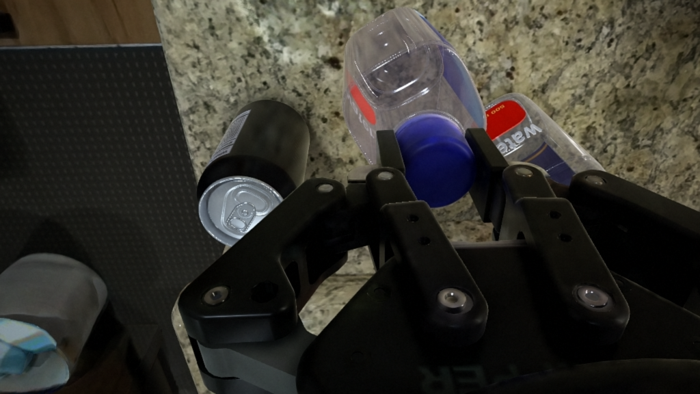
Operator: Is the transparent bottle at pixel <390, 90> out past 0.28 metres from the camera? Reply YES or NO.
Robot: NO
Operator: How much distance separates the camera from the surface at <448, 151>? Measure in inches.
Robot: The distance between the lens and the surface at <448, 151> is 5.7 inches.
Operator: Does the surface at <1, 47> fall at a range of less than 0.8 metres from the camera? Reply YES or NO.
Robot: NO
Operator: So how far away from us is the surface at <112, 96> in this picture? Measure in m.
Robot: From the viewpoint of this photo, the surface at <112, 96> is 1.280 metres away.
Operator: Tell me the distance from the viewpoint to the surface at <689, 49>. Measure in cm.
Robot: The distance from the camera to the surface at <689, 49> is 32.5 centimetres.
